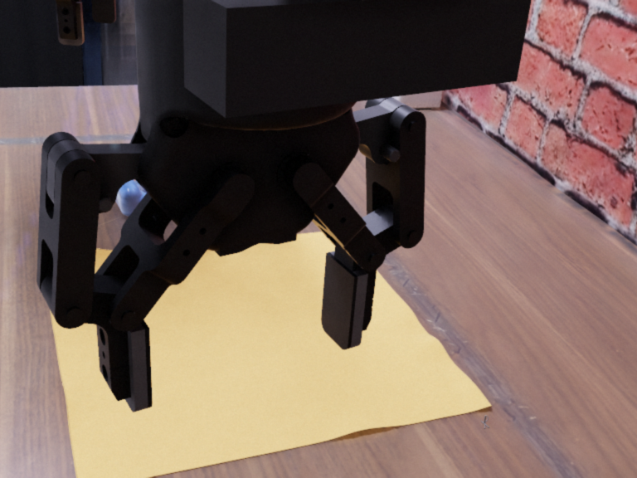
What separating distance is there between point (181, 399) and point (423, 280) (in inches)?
11.06

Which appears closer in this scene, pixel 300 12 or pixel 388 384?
pixel 300 12

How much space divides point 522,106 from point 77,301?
896 mm

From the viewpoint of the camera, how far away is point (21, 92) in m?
1.171

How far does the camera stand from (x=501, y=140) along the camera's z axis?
3.688 ft

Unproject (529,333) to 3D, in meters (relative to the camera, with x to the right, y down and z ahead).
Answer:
(0.184, 0.082, 0.710)

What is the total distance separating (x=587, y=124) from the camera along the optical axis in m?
0.939

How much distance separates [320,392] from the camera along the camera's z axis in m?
0.613

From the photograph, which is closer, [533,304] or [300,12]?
[300,12]

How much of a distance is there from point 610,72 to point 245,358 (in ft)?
1.751

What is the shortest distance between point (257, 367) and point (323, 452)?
4.09 inches

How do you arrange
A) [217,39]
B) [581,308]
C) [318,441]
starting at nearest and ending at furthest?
[217,39] < [318,441] < [581,308]

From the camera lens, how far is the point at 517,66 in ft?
0.749

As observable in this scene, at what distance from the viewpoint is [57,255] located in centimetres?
25.4

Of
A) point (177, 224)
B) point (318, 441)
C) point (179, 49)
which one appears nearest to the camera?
point (179, 49)

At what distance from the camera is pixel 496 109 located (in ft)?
3.700

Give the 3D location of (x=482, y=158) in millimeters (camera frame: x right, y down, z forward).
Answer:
(216, -105, 1074)

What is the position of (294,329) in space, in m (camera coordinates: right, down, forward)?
(-0.021, 0.076, 0.686)

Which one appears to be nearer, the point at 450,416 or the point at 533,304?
the point at 450,416

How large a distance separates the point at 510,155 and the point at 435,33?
91.5 centimetres

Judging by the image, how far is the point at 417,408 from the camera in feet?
1.987

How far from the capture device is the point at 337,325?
345 mm

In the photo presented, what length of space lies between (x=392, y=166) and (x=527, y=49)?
0.802m
